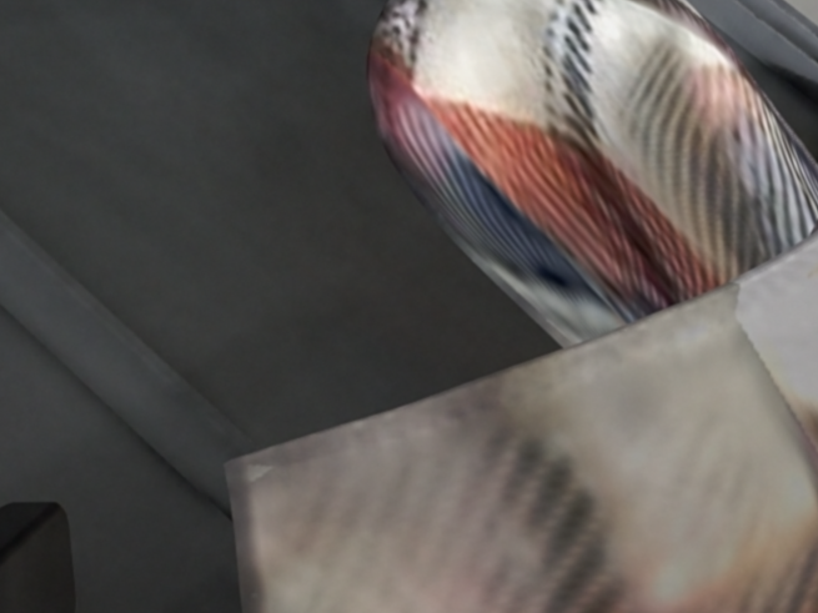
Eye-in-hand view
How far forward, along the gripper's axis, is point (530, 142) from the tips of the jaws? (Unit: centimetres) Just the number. 13.9
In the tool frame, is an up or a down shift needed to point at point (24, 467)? down
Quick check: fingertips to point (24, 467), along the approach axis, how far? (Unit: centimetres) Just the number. 7.4
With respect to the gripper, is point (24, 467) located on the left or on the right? left
